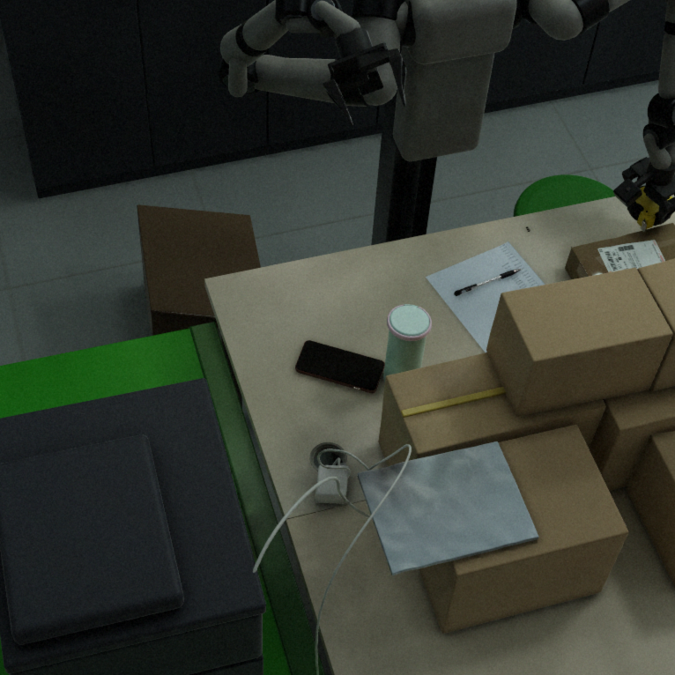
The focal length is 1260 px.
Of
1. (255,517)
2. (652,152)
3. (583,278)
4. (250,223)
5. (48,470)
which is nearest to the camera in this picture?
(48,470)

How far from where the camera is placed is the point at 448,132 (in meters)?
2.555

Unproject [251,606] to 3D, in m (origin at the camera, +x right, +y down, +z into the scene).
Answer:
(-0.128, 0.402, 1.888)

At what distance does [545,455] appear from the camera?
2.147 m

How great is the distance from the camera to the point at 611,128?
13.245 feet

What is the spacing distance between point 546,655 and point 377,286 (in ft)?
2.792

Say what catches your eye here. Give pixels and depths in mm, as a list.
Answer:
- mint green water bottle [418,322]: 2336 mm
- carton [531,498]: 2094 mm
- black phone [317,365]: 2499 mm
- box [545,345]: 2067 mm

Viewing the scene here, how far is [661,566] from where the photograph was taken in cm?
227.7

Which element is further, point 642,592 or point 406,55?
point 406,55

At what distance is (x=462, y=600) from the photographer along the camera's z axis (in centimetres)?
208.5

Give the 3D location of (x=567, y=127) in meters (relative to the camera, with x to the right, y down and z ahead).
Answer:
(0.732, -0.670, 4.031)

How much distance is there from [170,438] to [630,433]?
2.599ft

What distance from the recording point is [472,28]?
231.0 centimetres

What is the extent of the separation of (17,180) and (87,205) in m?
0.241

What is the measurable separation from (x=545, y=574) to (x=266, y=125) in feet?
6.760

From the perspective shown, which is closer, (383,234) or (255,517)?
(255,517)

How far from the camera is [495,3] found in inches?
90.20

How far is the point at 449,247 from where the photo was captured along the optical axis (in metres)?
2.715
